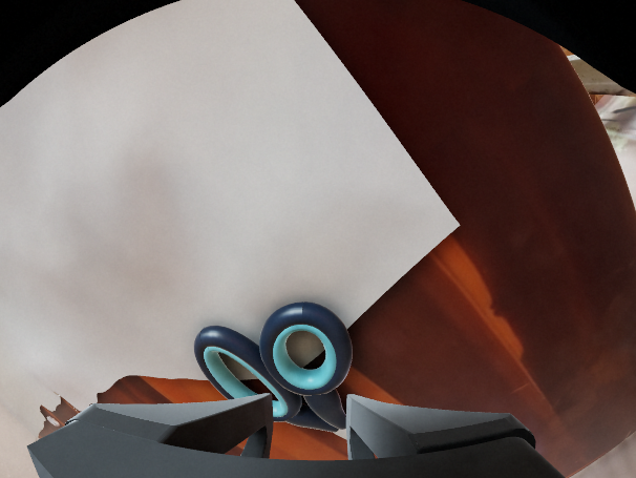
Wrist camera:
Prompt: Please tell me the depth of the spot at column 71, row 110 as seen from the camera. (Unit: centimetres) Roughly is fine. Number only.
Response: 12

Prompt: In this picture, how far from the camera is the spot at column 207, row 74? (Unit: centimetres) Roughly is fine. Number only.
Response: 12

Prompt: Find the depth of the spot at column 293, row 45. (Unit: centimetres) Roughly is fine. Number only.
Response: 11

